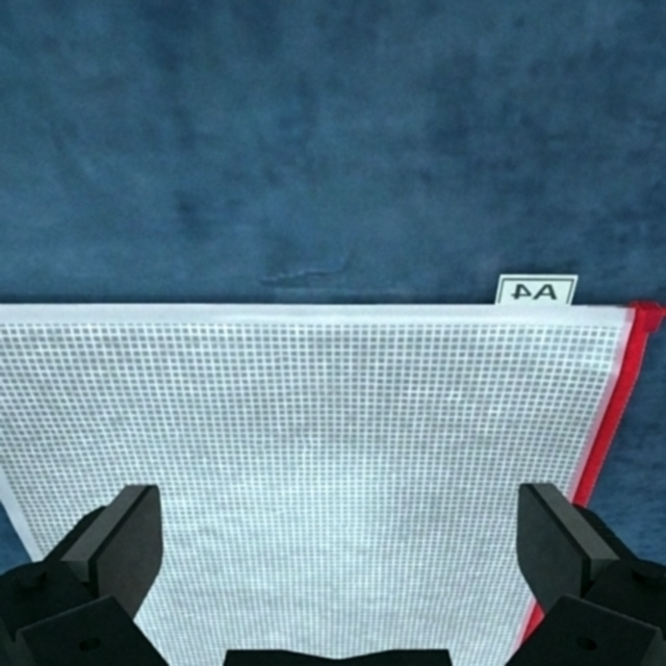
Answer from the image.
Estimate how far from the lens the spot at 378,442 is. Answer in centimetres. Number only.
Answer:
23.6
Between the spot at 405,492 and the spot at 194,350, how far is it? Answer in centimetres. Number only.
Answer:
11.0
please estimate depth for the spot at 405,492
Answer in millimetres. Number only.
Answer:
254
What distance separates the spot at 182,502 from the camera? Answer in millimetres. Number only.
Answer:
257
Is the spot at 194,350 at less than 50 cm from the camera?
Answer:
Yes
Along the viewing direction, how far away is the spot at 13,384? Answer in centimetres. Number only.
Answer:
21.9
